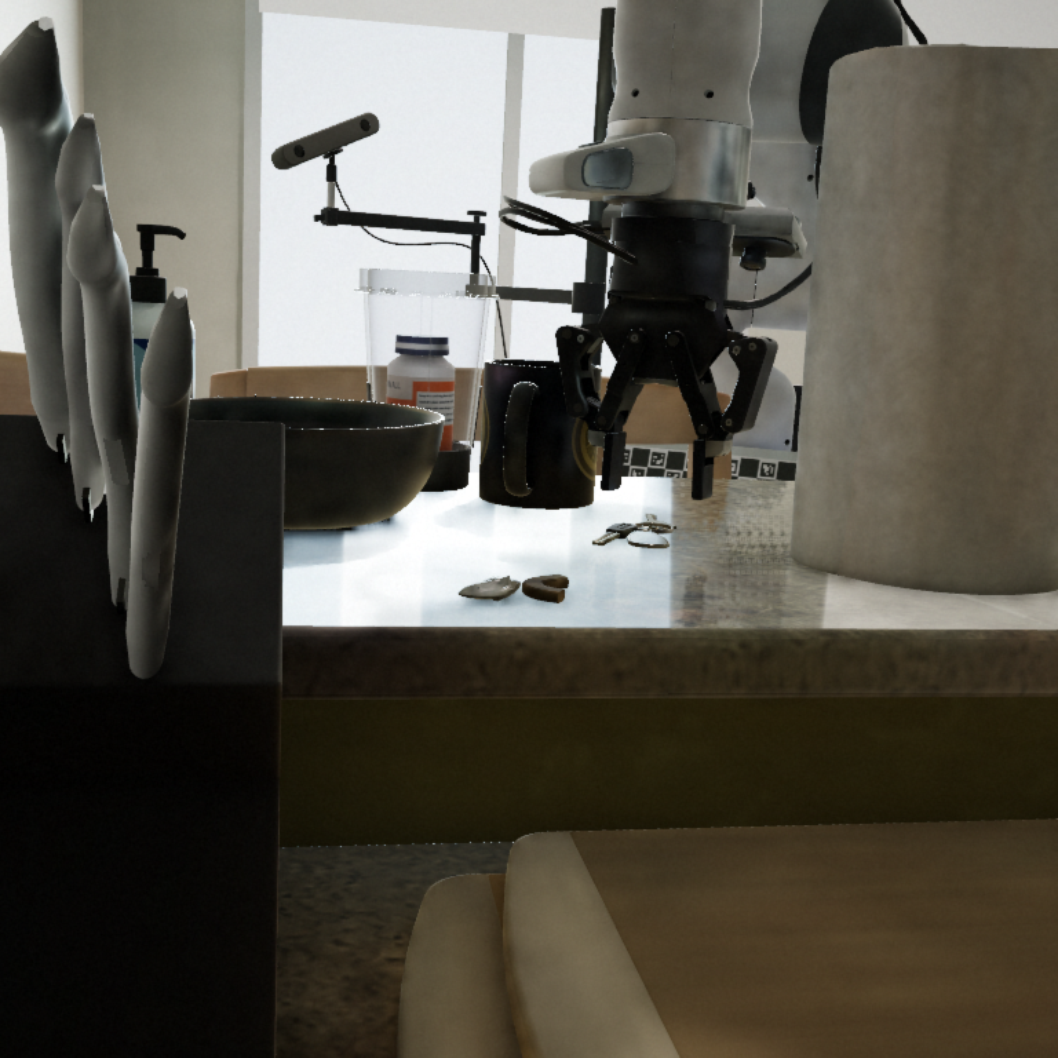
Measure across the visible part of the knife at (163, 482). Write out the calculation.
Actual size: about 1.1 cm
Edge pixels: (133, 481), (181, 484)
Apparent size = sqrt((181 - 133)^2 + (484 - 481)^2) = 48 px
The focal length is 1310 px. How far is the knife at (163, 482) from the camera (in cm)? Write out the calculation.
Depth = focal length * actual size / apparent size = 1310 * 1.1 / 48 = 30.0 cm
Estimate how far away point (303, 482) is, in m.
0.75
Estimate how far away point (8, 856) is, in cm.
38.0
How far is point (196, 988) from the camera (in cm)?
39.4
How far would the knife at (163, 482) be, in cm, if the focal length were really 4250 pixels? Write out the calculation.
Depth = focal length * actual size / apparent size = 4250 * 1.1 / 48 = 97.4 cm
